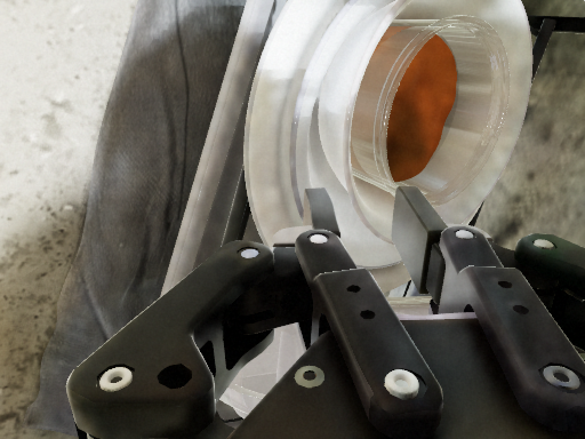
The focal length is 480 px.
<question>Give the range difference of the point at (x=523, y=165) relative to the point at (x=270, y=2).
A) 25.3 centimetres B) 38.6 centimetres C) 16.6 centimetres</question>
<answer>C</answer>
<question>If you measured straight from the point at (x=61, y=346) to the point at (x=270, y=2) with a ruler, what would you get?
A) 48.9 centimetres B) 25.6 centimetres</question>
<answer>B</answer>
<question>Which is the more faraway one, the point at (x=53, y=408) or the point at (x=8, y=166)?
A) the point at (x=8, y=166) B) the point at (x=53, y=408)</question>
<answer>B</answer>
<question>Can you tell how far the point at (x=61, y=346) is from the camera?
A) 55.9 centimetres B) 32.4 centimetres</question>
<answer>B</answer>
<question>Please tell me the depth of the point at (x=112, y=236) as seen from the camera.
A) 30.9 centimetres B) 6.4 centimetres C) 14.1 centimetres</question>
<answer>A</answer>
